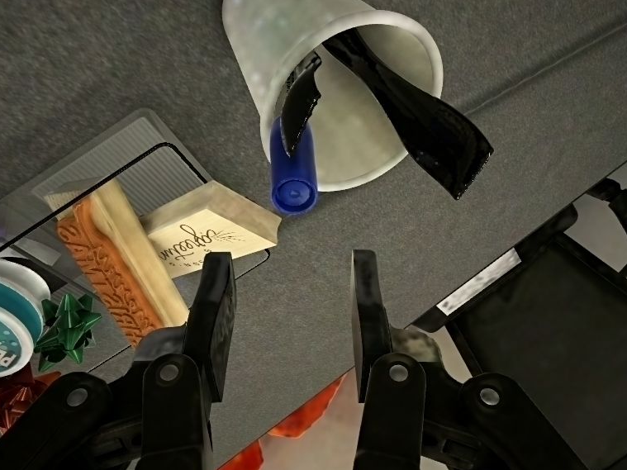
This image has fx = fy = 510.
what is the distance from camera to the green gift bow located at x=63, y=324 minus the distance to point x=432, y=100
No need to be exact. Reply in plain English. It's 0.13 meters deeper.
Calculate the distance from point x=605, y=313 to the green gift bow located at x=63, y=324. No need to be exact. Reply in plain English. About 1.12 meters, straight-line.
Estimate the camera's range to point x=619, y=21. No need to be exact. Reply in plain English. Around 0.42 meters.
